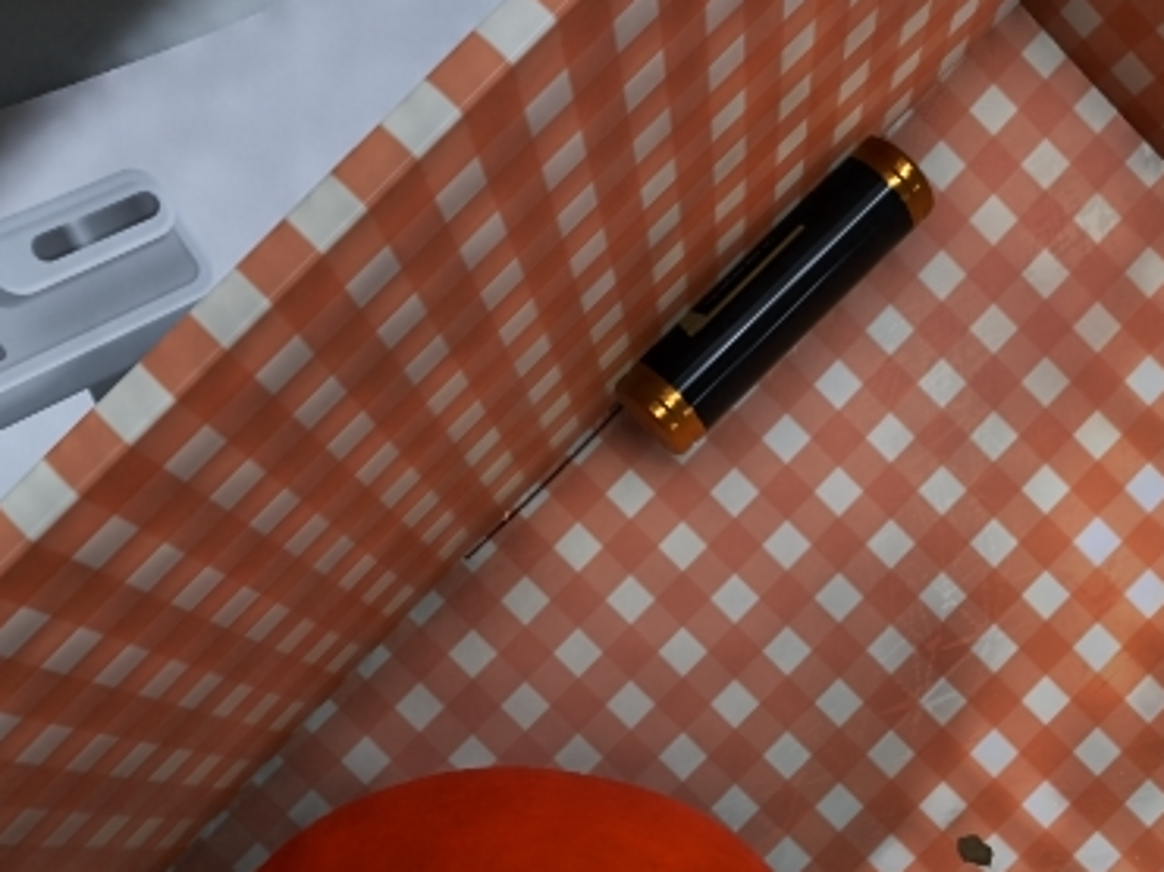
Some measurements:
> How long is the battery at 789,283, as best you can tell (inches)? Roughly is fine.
2 inches
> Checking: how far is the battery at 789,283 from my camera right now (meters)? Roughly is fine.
0.19 meters
